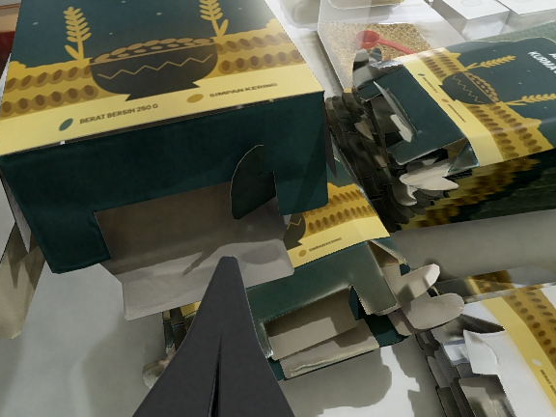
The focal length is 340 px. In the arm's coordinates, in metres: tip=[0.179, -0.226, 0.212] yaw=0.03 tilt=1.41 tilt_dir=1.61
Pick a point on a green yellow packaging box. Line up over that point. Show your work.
Green yellow packaging box: at (530, 79)
Where the gripper would land: (241, 352)
Gap right in the image ~ 0.229 m
Gap up in the image ~ 0.194 m
Image right, in the arm's axes = (cos(yaw), sin(yaw)) = (cos(0.03), sin(0.03)) = (1.000, 0.030)
Image up, in the arm's axes = (-sin(yaw), cos(yaw)) = (-0.030, 1.000)
Move = gap right * image right + gap up * image up = 0.229 * (1.000, 0.030) + 0.194 * (-0.030, 1.000) = (0.223, 0.201) m
Goal = tip + move = (0.179, -0.226) + (0.223, 0.201) = (0.402, -0.025) m
Distance to move = sqrt(0.223**2 + 0.201**2) = 0.300 m
Already lined up (within 0.02 m)? 0.300 >= 0.02, so no
